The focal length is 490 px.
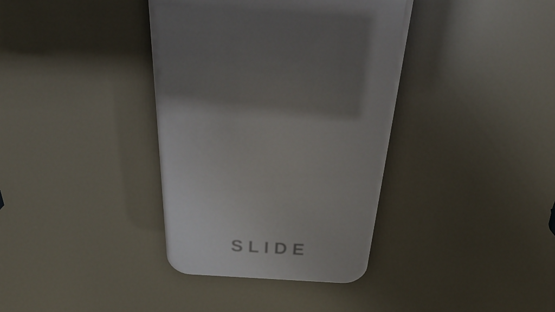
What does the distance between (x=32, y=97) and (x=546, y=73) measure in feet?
0.45

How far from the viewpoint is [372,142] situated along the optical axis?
116 millimetres

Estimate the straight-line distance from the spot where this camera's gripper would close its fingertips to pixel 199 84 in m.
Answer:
0.04

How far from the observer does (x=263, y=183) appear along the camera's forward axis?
122 mm

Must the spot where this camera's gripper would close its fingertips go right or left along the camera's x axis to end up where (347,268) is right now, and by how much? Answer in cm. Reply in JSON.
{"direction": "right", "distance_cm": 2.0}

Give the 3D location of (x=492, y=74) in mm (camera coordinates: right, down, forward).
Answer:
(56, -21, 127)

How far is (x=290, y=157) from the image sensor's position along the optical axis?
0.12 m

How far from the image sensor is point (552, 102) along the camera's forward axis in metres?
0.13

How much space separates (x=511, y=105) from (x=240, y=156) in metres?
0.07

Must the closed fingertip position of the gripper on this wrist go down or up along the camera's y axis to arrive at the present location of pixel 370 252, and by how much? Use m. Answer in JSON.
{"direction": "down", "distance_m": 0.031}

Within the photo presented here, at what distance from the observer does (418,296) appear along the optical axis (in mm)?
164

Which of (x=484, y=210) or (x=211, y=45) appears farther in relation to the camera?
(x=484, y=210)

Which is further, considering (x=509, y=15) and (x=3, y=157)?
(x=3, y=157)

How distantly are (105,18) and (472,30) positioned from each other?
9.2cm

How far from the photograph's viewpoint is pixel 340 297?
16.5cm

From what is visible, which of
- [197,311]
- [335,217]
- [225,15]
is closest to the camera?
[225,15]

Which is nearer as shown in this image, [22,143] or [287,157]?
[287,157]

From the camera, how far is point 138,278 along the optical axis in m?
0.16

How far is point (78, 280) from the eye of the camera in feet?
0.54

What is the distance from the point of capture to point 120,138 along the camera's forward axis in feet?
0.46

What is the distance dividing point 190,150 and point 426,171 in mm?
69

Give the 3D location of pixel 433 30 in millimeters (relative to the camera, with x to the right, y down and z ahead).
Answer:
(39, -32, 123)

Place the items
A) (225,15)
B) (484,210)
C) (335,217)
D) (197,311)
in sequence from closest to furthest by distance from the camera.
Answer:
(225,15) < (335,217) < (484,210) < (197,311)

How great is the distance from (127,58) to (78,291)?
0.284ft

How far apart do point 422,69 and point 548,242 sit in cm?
7.2

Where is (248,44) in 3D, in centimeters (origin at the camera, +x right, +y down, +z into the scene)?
(-0.6, -2.4, 10.6)

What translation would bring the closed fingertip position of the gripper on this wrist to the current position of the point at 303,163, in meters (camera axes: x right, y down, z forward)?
(0.007, 0.002, 0.045)
